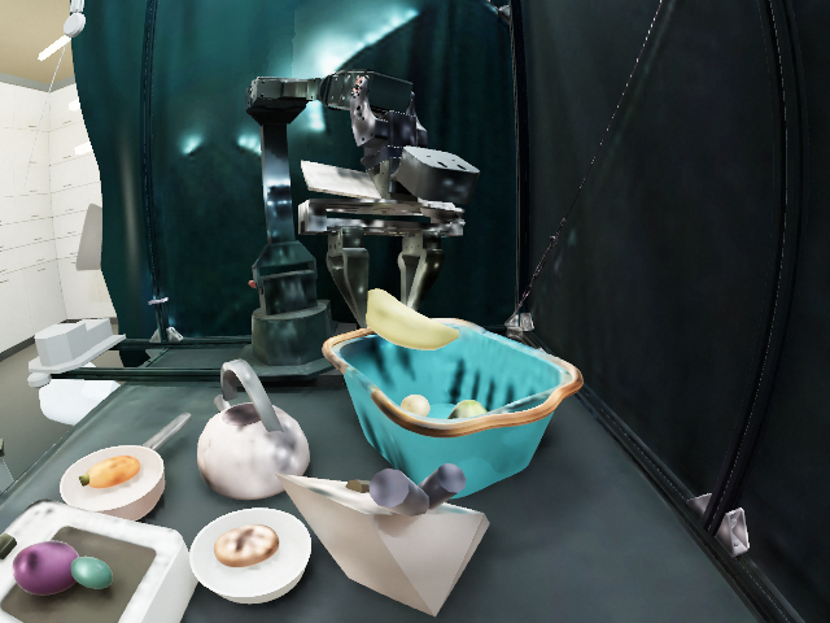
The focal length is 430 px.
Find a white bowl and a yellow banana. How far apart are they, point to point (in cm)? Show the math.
White bowl: pixel (280, 575), depth ≈ 28.0 cm
Yellow banana: pixel (398, 327), depth ≈ 34.0 cm
Gap across the image ≈ 21.6 cm
Depth gap = 34.0 − 28.0 = 6.0 cm
Straight-line distance = √(gap across the image² + depth gap²) = √(21.6² + 6.0²) = 22.4 cm
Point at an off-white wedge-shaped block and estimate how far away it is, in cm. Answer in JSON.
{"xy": [378, 550], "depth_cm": 21.6}
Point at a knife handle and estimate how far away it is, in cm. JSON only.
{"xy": [451, 476], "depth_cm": 22.7}
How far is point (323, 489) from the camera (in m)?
0.219
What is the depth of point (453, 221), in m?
0.390
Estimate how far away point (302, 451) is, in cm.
41.6
